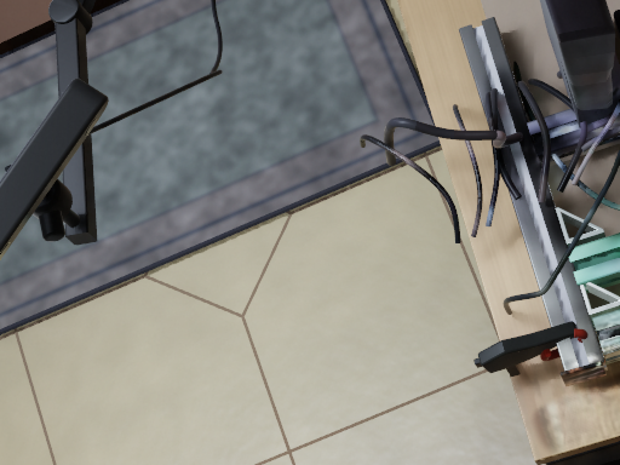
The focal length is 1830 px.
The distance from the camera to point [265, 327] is 9.4ft.
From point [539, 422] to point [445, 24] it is 1.5ft.
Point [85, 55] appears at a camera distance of 5.1ft.
